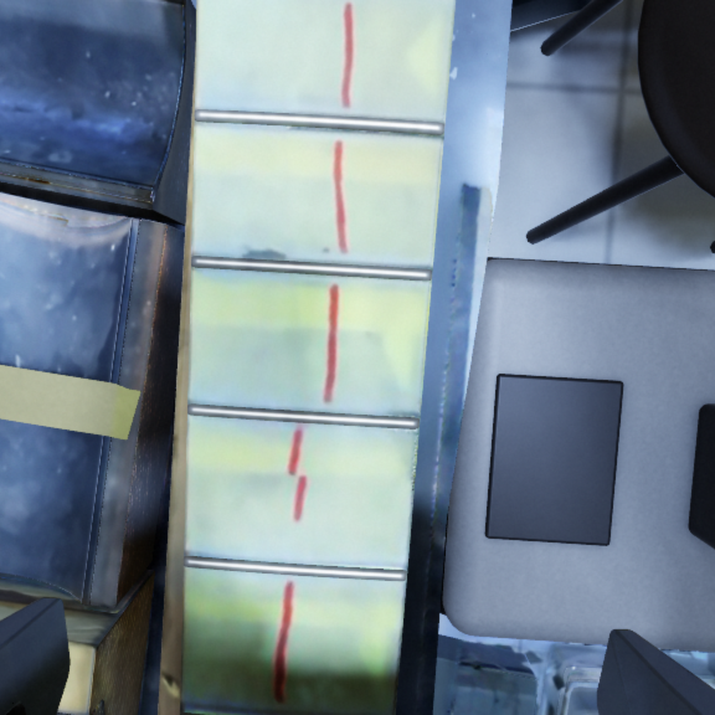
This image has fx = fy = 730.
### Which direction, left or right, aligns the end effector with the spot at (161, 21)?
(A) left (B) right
A

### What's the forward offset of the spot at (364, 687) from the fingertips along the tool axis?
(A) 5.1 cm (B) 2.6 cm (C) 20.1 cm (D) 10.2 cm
B

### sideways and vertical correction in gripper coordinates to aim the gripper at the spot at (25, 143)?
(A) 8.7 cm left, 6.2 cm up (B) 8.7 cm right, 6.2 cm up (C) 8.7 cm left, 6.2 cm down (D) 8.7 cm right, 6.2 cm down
A

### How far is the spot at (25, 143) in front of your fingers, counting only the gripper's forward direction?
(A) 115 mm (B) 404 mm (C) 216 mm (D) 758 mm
A

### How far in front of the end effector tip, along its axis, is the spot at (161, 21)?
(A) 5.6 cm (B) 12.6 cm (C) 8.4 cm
B

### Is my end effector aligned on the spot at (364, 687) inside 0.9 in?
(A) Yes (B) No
B

